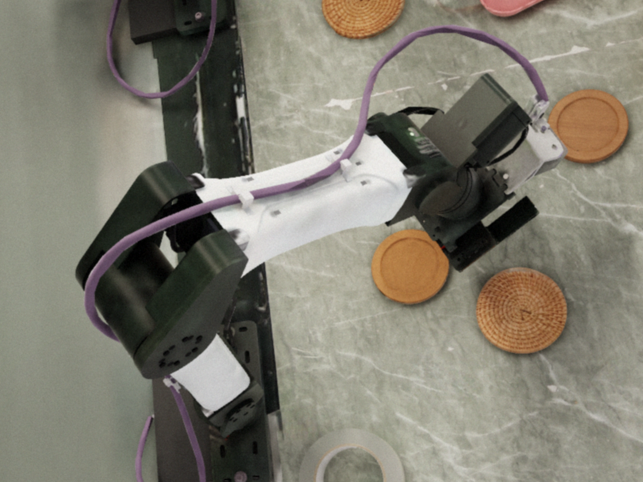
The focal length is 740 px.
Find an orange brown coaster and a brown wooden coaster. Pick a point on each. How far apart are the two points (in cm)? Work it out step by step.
Orange brown coaster: at (400, 260), depth ≈ 89.2 cm
Brown wooden coaster: at (574, 115), depth ≈ 88.1 cm
Difference in the image plane ≈ 26.9 cm
Depth difference = 89.2 − 88.1 = 1.1 cm
Total distance = √(difference in the image plane² + depth difference²) = √(26.9² + 1.1²) = 26.9 cm
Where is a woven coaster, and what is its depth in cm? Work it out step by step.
Position in the image: (513, 324)
Edge pixels: (475, 310), (566, 310)
Size in the image = 566 − 475 = 91 px
Real size ≈ 10.2 cm
Distance from the camera = focal length × real size ÷ size in the image = 740 × 10.2 ÷ 91 = 82.9 cm
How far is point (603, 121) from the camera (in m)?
0.87
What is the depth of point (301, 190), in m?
0.52
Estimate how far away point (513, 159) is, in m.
0.73
